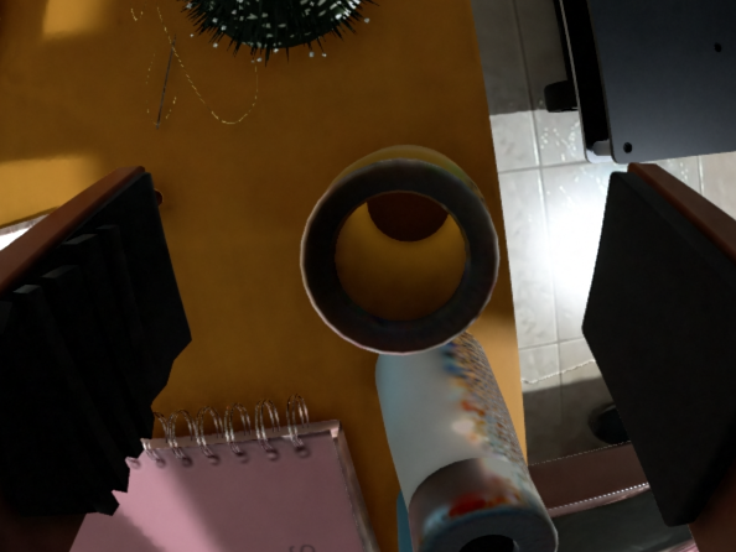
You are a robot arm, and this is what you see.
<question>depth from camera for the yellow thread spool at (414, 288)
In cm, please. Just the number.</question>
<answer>12.0</answer>
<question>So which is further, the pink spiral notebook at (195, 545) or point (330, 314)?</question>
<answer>pink spiral notebook at (195, 545)</answer>
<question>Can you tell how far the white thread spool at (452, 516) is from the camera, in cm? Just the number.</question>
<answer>9.1</answer>
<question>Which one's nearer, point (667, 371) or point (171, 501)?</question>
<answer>point (667, 371)</answer>
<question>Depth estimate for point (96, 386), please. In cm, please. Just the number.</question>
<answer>4.7</answer>
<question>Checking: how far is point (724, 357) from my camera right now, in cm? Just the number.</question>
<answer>3.5</answer>
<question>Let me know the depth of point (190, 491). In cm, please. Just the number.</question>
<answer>19.9</answer>
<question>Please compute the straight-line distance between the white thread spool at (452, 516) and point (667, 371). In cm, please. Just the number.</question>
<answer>6.0</answer>
